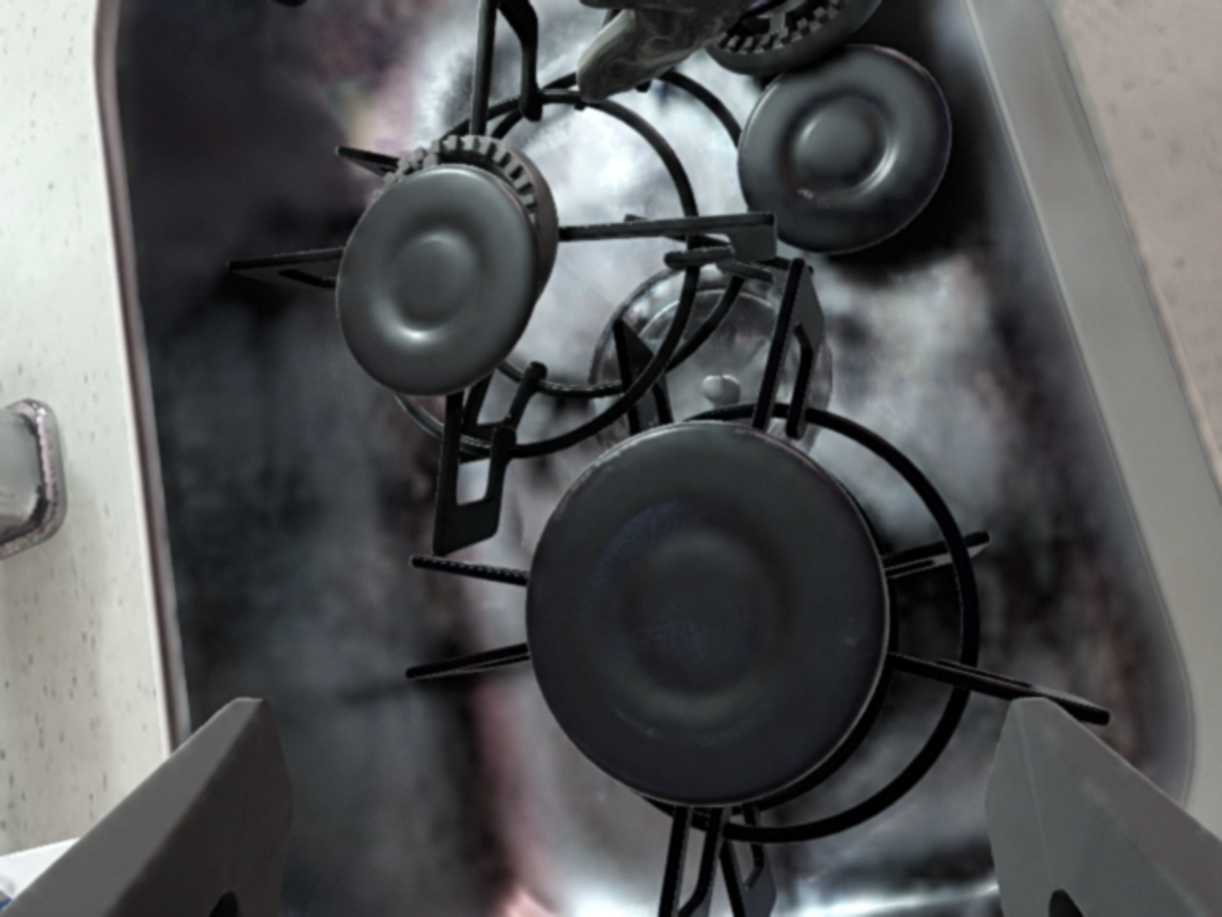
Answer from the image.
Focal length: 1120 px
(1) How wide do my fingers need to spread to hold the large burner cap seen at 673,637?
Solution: About 99 mm
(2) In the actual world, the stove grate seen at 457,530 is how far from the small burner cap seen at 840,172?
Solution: About 178 mm
